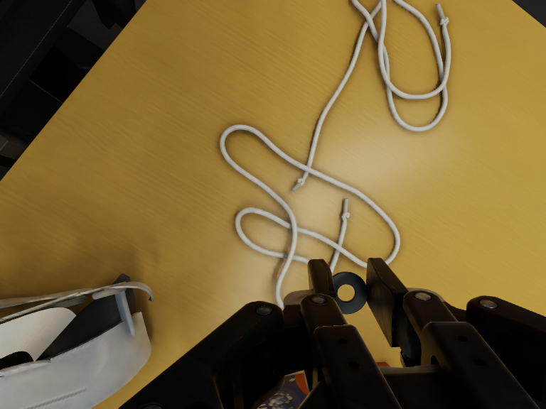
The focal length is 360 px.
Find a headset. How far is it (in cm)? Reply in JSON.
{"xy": [82, 364], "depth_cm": 32.7}
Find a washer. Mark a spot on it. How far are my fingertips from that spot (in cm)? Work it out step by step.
Where the fingertips would meet: pixel (345, 278), depth ≈ 16.7 cm
Washer: pixel (360, 294), depth ≈ 16.6 cm
Ahead = object depth − fingertip depth = 16.6 − 16.7 = -0.1 cm
Right of the fingertips ≈ 0.7 cm
Down from the fingertips ≈ 0.7 cm
Distance = √(ahead² + right² + down²) = √((-0.1)² + 0.7² + 0.7²) = 1.0 cm
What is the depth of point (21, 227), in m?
0.42
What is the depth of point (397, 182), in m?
0.48
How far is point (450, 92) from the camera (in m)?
0.49
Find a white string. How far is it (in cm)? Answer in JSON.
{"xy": [333, 263], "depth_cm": 45.1}
